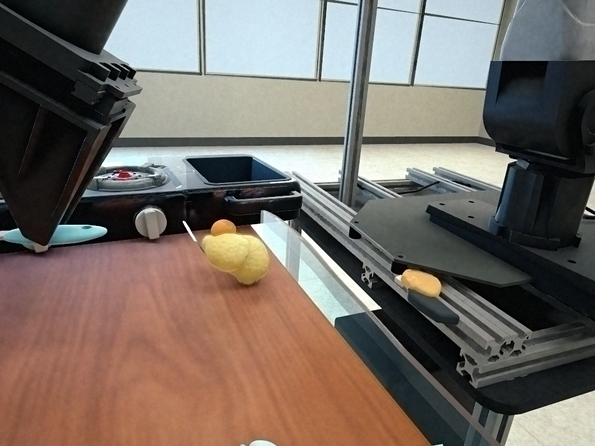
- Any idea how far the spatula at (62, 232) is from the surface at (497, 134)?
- roughly 318 mm
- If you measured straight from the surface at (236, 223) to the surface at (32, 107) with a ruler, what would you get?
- About 258 mm.
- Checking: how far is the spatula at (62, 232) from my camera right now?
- The camera is 222 mm from the spatula at (62, 232).
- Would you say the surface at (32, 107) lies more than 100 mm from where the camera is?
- yes
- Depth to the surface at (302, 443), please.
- About 187 mm from the camera.
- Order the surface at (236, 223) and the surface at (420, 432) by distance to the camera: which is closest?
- The surface at (420, 432) is in front.
